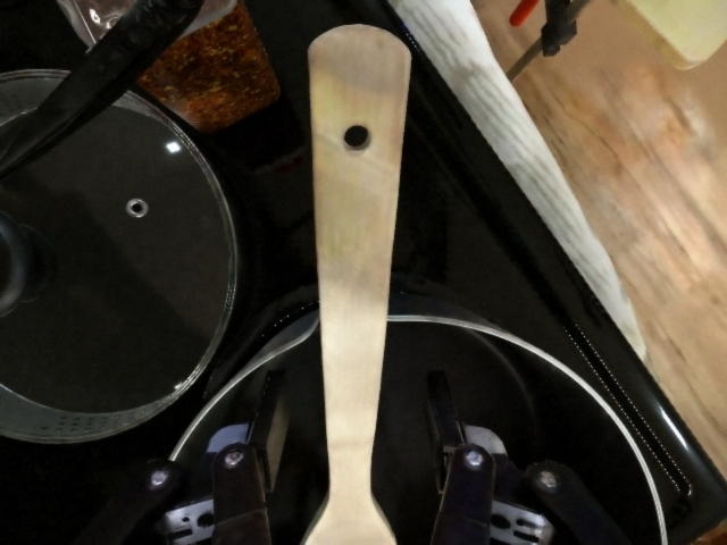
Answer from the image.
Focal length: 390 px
distance between pixel (618, 156) and the wooden spoon at (354, 74) (centimeters): 133
nearer the camera, pixel (661, 351) or the wooden spoon at (354, 74): wooden spoon at (354, 74)
deeper object, pixel (618, 156) vs pixel (451, 234): pixel (618, 156)
pixel (284, 91) depth from viewpoint (centimeters): 25
pixel (390, 369) depth estimate (centimeters): 24
pixel (429, 50) depth value (centimeters): 31
